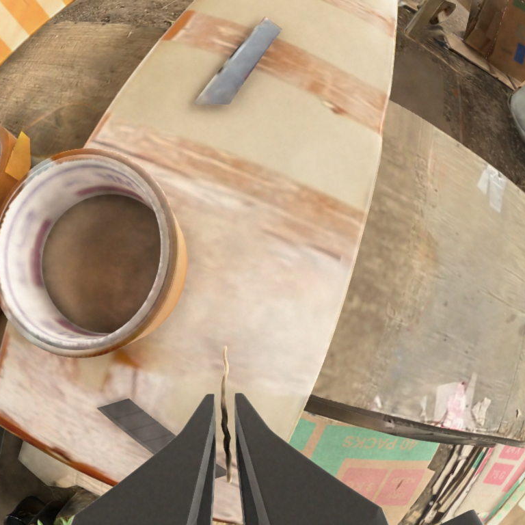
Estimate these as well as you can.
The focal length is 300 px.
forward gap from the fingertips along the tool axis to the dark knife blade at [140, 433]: 0.9 inches
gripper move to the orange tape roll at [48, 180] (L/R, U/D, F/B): Left by 3.2 inches, up by 3.3 inches, forward by 1.5 inches
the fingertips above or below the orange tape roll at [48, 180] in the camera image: Below
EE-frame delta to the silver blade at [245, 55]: Right by 0.6 inches, up by 6.6 inches, forward by 4.5 inches
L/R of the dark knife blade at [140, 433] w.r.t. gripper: Left
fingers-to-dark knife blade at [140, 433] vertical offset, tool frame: Down by 1.8 inches
